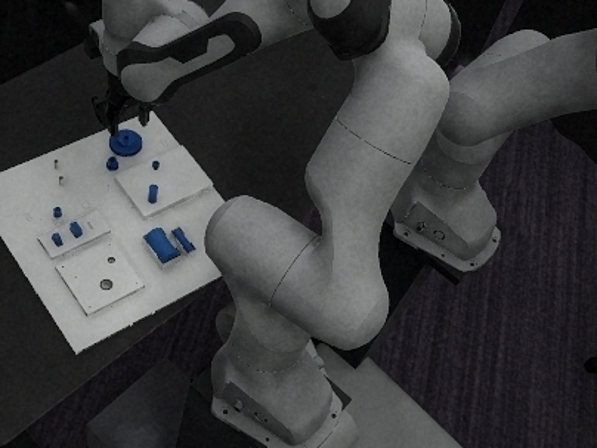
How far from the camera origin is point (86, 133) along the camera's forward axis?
148.8cm

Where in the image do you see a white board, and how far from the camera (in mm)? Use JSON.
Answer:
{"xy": [89, 305], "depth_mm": 1267}

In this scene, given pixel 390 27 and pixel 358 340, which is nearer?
pixel 390 27

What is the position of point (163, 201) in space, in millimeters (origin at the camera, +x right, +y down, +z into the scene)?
(-245, -40, 1410)

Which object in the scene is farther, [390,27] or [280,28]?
[280,28]

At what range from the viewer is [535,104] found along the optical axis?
116.6 cm

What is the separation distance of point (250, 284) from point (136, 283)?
1.339 ft

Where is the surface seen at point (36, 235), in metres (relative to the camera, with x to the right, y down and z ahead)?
(-0.455, 0.020, 1.330)

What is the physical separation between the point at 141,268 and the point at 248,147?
1.176 ft

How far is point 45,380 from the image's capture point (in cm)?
119.4

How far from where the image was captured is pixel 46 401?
1.18 metres

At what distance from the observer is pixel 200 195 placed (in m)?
1.45

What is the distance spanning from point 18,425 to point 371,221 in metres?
0.63

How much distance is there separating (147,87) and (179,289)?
14.38 inches

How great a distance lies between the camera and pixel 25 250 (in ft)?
4.30

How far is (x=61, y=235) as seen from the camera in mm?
1331

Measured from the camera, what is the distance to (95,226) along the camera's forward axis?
135.5 cm

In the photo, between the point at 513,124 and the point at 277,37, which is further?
the point at 513,124
